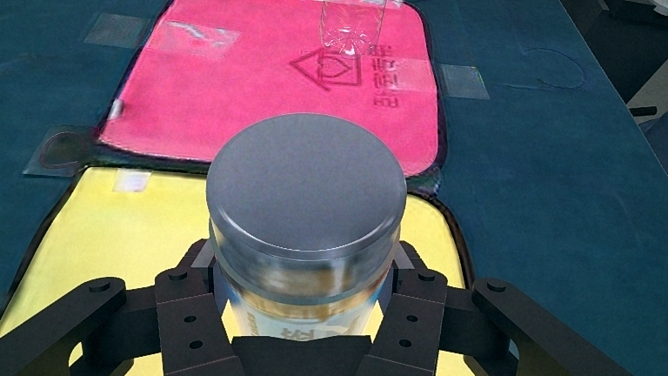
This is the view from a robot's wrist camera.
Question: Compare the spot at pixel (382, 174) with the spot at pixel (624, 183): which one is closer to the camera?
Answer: the spot at pixel (382, 174)

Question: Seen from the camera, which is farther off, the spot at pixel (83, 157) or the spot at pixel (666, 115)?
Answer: the spot at pixel (666, 115)

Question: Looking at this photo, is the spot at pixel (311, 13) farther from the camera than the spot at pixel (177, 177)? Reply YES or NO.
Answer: YES

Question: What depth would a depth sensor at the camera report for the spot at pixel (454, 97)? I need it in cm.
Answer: 41 centimeters

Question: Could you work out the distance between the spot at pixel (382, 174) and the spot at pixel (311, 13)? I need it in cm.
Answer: 41 centimeters

